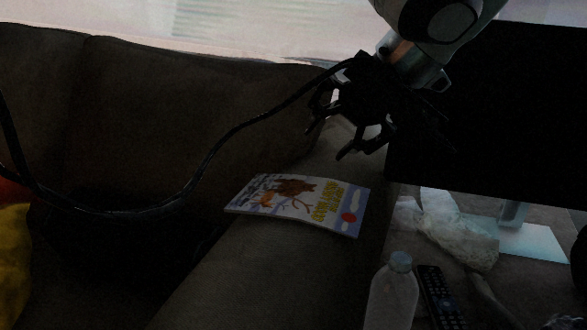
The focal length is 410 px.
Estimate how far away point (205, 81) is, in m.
0.926
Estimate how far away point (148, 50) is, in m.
1.005
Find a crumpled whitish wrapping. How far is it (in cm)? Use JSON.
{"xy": [481, 250], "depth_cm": 83.3}
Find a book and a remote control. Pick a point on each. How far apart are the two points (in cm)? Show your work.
Book: pixel (282, 202), depth ≈ 70.2 cm
Remote control: pixel (446, 318), depth ≈ 65.7 cm
Difference in the image plane ≈ 32.2 cm
Depth difference = 70.2 − 65.7 = 4.5 cm
Distance = √(difference in the image plane² + depth difference²) = √(32.2² + 4.5²) = 32.5 cm
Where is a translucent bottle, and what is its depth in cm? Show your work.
Position in the image: (382, 314)
Edge pixels: (368, 295), (417, 304)
Size in pixels = √((417 − 368)² + (304 − 295)²) = 50 px
Physical size ≈ 6.3 cm
Depth = focal length × physical size / size in pixels = 410 × 6.3 / 50 = 51.7 cm
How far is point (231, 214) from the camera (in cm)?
96.1
